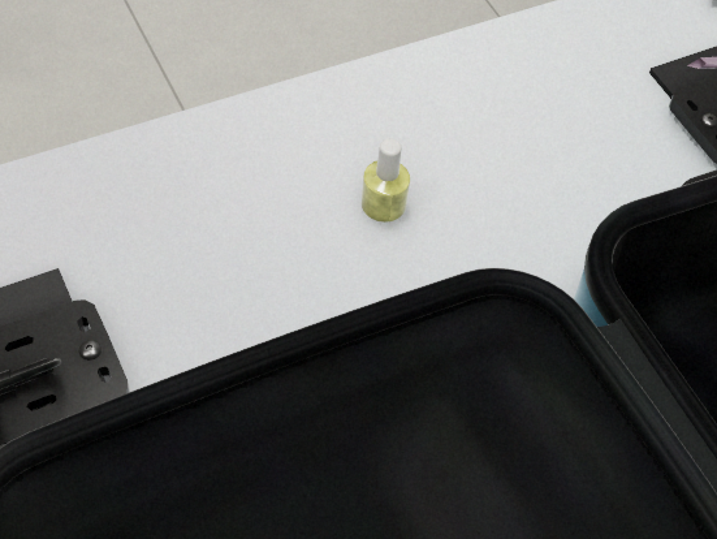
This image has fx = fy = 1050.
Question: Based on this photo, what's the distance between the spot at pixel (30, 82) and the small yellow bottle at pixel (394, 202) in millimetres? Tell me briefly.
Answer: That's roughly 1240 mm.

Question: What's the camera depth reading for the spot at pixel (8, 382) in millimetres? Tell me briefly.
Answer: Roughly 530 mm.

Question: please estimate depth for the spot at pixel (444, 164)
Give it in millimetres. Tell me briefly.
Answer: Somewhere near 712 mm.

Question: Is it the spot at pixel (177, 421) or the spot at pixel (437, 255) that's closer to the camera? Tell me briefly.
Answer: Should be the spot at pixel (177, 421).

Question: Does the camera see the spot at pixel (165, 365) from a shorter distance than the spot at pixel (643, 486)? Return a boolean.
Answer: false

